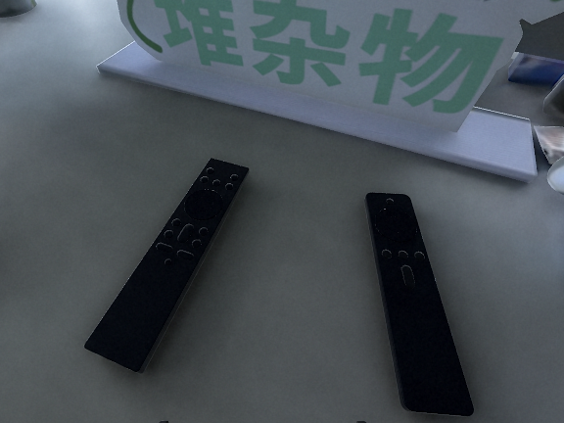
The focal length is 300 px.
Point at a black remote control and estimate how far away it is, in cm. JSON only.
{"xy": [426, 359], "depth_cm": 17.2}
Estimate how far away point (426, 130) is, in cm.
30.2
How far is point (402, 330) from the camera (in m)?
0.182
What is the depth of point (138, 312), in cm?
18.6
